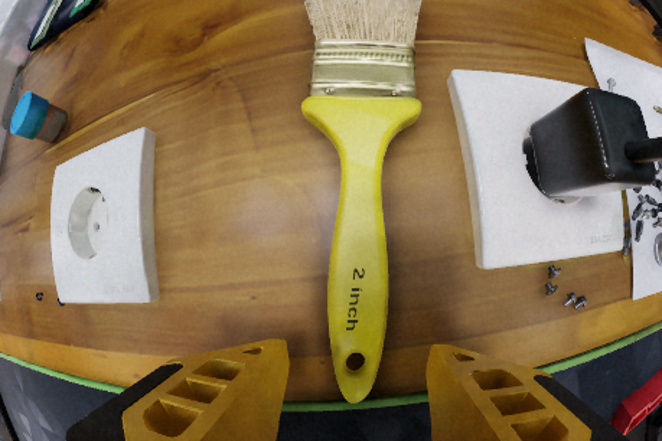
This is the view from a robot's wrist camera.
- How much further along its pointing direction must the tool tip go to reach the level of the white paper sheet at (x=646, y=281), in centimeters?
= 2.8
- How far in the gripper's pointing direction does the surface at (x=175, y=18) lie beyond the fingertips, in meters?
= 0.100
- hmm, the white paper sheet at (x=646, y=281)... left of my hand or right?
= right
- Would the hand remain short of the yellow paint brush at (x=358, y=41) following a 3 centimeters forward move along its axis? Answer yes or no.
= Yes
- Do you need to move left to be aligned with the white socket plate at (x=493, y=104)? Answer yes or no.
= No
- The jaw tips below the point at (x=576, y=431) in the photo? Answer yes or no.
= No
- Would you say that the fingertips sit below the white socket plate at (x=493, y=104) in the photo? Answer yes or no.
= Yes
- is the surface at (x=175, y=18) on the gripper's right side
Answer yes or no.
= No
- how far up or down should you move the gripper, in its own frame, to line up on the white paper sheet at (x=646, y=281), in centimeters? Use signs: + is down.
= -1.1
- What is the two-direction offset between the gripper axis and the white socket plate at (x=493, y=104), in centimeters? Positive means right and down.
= [5.4, -8.1]
